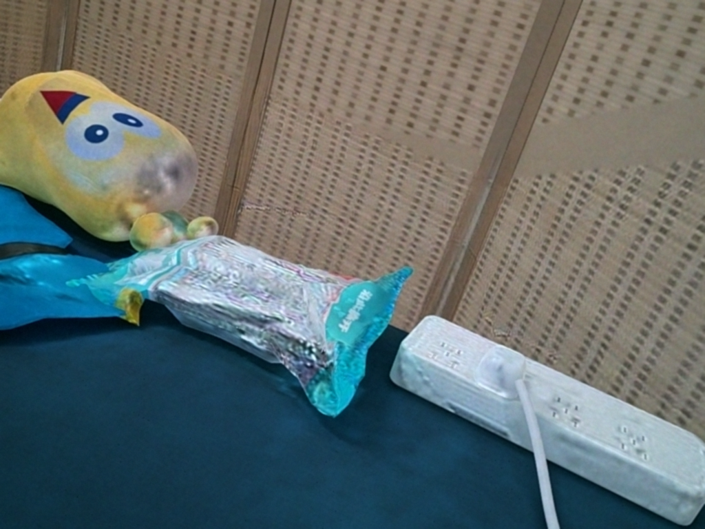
Estimate the distance between the camera and the yellow plush toy @ (x=89, y=171). Answer in a sentence.
The yellow plush toy @ (x=89, y=171) appears at a camera distance of 46.3 centimetres.

Measure the yellow plush toy @ (x=89, y=171) to the spot at pixel (x=590, y=351), straight line. Reply in plain English.
Straight-line distance, the yellow plush toy @ (x=89, y=171) to the spot at pixel (x=590, y=351): 64.1 centimetres.

Is the spot at pixel (x=671, y=321) more distant from the camera than 30 centimetres? Answer yes or no.
Yes

If I'm looking through this camera, how far away is the spot at pixel (x=590, y=351)? Answer in a sentence.
Relative to the camera, the spot at pixel (x=590, y=351) sits at a depth of 84.6 centimetres.

